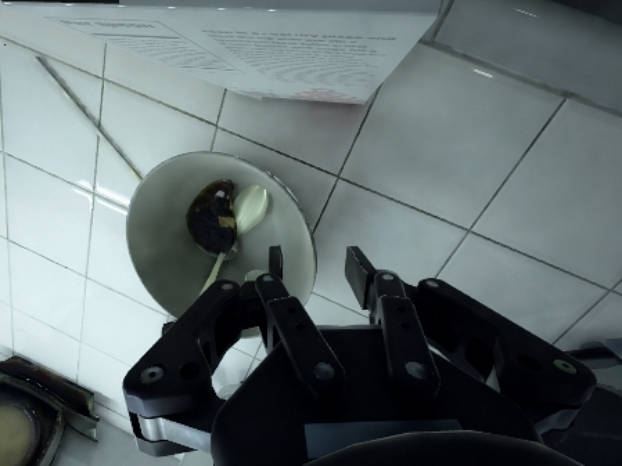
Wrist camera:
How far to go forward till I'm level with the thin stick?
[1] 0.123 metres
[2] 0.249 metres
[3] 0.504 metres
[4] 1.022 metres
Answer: [1] 0.123 metres
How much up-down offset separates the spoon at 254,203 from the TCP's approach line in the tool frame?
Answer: 0.016 metres up.
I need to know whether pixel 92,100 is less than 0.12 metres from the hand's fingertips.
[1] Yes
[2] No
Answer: [2] No
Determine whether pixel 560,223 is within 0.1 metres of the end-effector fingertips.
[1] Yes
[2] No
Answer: [2] No
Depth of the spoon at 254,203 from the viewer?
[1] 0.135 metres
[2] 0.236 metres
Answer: [2] 0.236 metres
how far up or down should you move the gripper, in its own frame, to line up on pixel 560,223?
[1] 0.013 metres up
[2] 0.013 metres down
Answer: [1] 0.013 metres up
